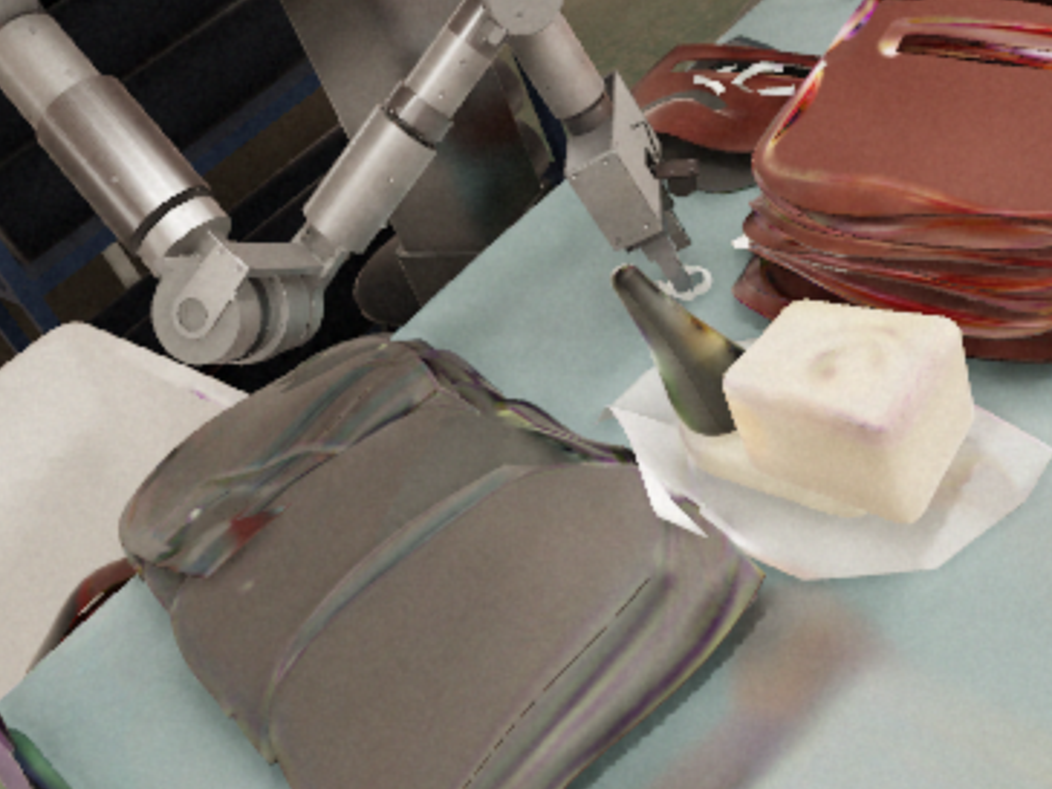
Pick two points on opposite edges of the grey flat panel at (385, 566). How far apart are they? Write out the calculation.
Physical size ≈ 22.0 cm
Endpoints: (289, 646), (508, 465)
Size in the image = √((508 − 289)² + (646 − 465)²) = 284 px
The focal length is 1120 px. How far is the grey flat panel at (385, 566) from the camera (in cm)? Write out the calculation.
Depth = focal length × physical size ÷ size in the image = 1120 × 22.0 ÷ 284 = 86.8 cm
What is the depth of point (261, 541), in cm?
93.4
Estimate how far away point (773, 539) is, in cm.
75.6
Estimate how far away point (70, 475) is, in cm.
173.0
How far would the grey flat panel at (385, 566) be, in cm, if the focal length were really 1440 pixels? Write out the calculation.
Depth = focal length × physical size ÷ size in the image = 1440 × 22.0 ÷ 284 = 111.5 cm
